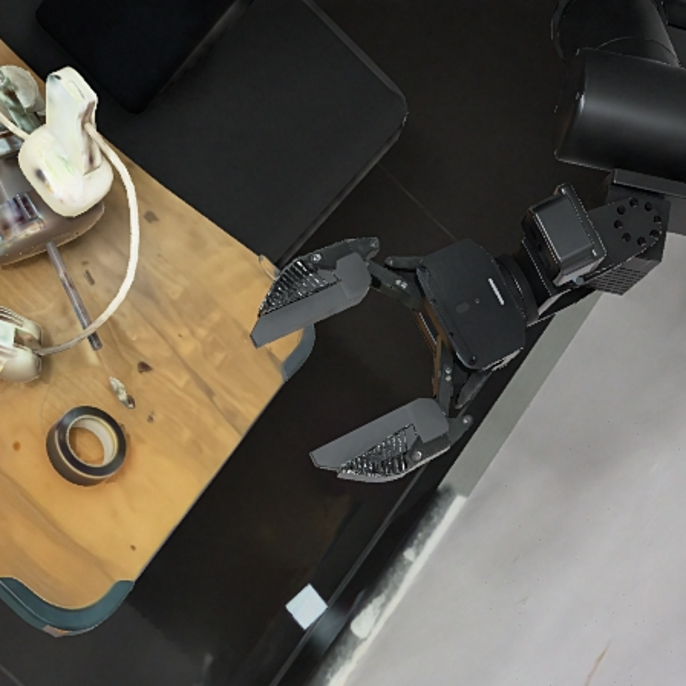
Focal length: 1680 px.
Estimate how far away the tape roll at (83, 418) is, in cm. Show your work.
True size: about 5.8 cm
Edge pixels: (58, 473), (113, 418)
Apparent size = sqrt((113 - 58)^2 + (473 - 418)^2) = 78 px
Depth = focal length * true size / apparent size = 1680 * 5.8 / 78 = 124.9 cm
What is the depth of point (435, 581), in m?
1.77
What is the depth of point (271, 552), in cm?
189.1
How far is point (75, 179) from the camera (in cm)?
118.9
